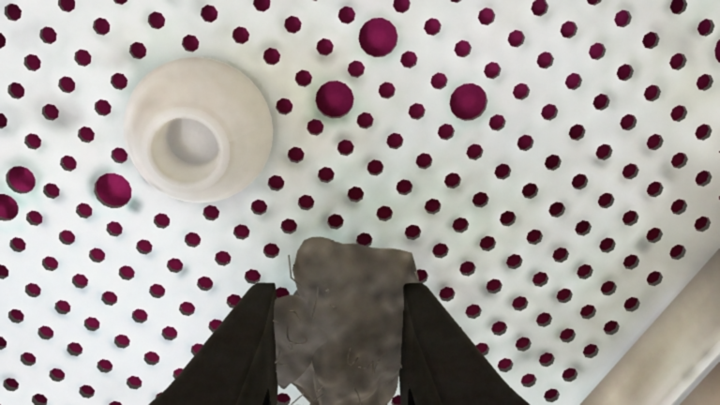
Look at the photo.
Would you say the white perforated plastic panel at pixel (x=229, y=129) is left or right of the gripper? The white perforated plastic panel at pixel (x=229, y=129)? left.
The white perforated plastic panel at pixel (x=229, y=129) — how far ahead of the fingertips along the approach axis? Something like 0.7 centimetres.
